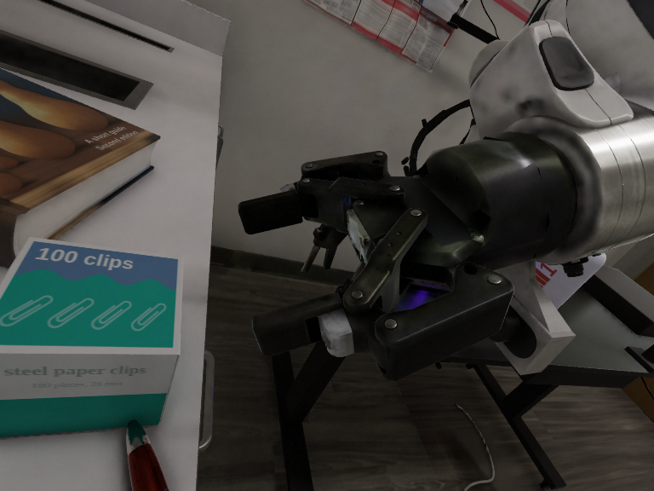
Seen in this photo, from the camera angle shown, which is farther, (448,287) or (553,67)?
(448,287)

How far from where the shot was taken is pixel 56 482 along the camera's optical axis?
15.0 centimetres

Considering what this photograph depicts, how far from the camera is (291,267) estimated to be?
1748 mm

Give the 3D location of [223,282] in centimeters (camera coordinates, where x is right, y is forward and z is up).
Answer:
(-46.6, 155.5, -16.7)

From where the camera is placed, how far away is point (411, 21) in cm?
120.5

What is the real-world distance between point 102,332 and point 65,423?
5.1cm

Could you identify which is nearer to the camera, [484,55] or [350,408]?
[484,55]

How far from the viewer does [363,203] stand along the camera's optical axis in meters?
0.197

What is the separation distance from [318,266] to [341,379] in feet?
1.963

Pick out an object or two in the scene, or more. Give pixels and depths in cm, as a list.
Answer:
- red pen [143, 475]: 15.3 cm

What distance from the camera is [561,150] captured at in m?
0.177

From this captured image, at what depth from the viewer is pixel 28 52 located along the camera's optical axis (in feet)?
1.803

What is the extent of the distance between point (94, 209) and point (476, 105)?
1.020ft

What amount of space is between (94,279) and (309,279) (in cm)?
166.0

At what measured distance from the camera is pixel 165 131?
48.4cm

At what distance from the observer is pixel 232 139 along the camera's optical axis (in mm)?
1311

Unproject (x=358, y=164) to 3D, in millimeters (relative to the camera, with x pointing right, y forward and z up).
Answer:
(21, 228, 53)

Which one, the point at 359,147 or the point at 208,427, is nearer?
the point at 208,427
